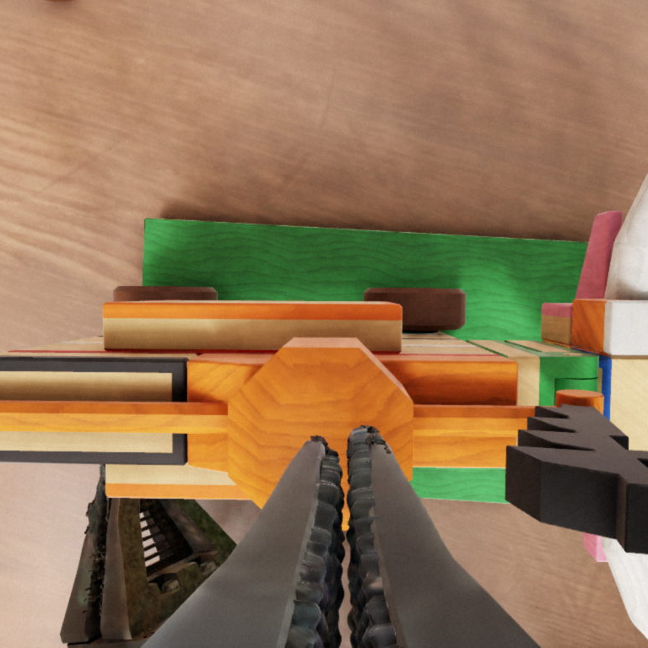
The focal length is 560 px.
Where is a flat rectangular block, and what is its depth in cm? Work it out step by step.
Location: (130, 332)
Opposite edges: (103, 325), (402, 327)
Size in pixels = √((402 − 103)² + (327 − 325)²) = 299 px
True size ≈ 9.5 cm
Distance = focal length × true size ÷ size in pixels = 560 × 9.5 ÷ 299 = 17.8 cm
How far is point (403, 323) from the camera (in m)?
0.261
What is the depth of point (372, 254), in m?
0.310
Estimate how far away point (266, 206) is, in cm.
33.3
